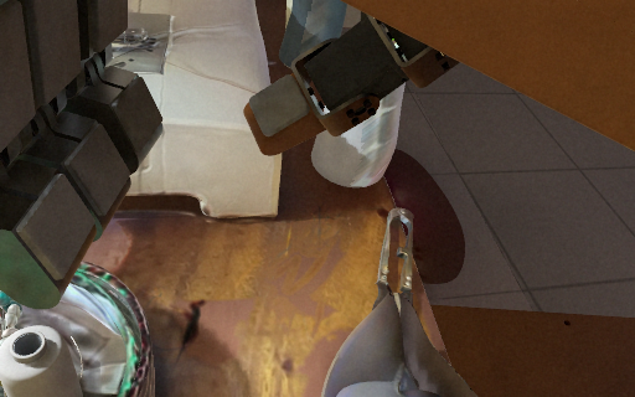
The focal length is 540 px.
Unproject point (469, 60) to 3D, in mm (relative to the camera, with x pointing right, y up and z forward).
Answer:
(27, 25, 97)

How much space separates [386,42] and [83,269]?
183mm

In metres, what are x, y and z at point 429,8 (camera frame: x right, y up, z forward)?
(0.019, 0.032, 0.092)

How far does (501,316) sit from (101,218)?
899mm

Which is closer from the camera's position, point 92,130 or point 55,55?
point 55,55

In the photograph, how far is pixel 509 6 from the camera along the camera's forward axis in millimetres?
91

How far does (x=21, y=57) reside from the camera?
0.137 m

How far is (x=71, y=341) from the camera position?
0.811ft

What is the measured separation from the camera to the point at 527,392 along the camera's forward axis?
863mm

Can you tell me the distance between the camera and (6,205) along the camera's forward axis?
0.148m

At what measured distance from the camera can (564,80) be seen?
0.098 meters

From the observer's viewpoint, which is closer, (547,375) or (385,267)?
(385,267)

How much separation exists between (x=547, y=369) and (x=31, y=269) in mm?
919

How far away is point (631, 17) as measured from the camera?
9.1 centimetres

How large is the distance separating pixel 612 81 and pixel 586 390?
0.935m

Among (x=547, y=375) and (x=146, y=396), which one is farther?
(x=547, y=375)

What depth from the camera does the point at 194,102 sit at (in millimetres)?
320
